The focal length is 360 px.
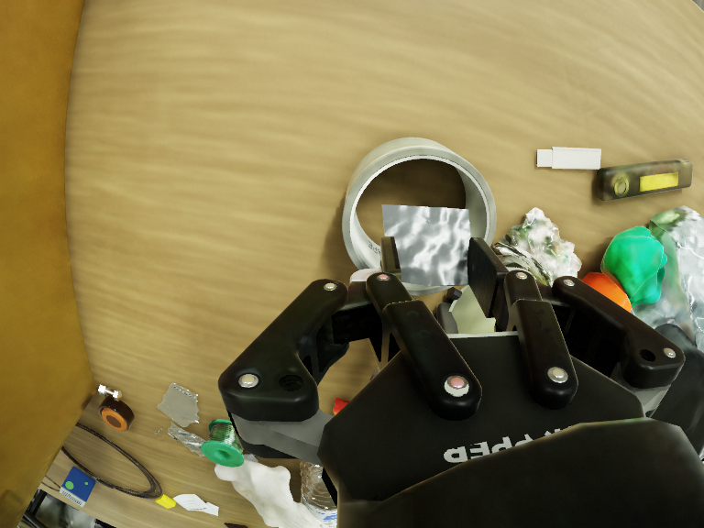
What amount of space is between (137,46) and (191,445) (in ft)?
1.354

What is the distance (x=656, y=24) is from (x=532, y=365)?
0.294 metres

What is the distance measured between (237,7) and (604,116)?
10.30 inches

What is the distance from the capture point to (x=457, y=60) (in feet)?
0.635

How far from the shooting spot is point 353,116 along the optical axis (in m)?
0.213

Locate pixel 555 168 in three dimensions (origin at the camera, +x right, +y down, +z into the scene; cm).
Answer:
(14.2, -6.7, 21.8)

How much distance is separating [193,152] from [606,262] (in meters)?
0.311

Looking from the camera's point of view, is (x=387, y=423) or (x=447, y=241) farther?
(x=447, y=241)

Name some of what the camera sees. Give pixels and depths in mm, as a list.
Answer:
- white paper tag [208,508]: 454 mm
- grey tape roll [484,214]: 194 mm
- dark cable [70,456]: 440 mm
- green spool [222,434]: 333 mm
- green toy [631,249]: 206 mm
- white cloth [280,505]: 316 mm

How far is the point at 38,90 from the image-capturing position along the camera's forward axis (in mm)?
161

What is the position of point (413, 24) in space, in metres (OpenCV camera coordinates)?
(0.038, -0.147, 0.184)

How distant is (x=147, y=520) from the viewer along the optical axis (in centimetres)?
54.9

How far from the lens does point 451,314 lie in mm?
255

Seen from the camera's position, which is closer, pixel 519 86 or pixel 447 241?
pixel 447 241

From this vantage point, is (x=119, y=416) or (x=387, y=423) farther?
(x=119, y=416)

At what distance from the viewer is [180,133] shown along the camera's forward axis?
0.218 meters

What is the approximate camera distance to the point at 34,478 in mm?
206

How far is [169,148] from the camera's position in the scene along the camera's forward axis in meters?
0.222
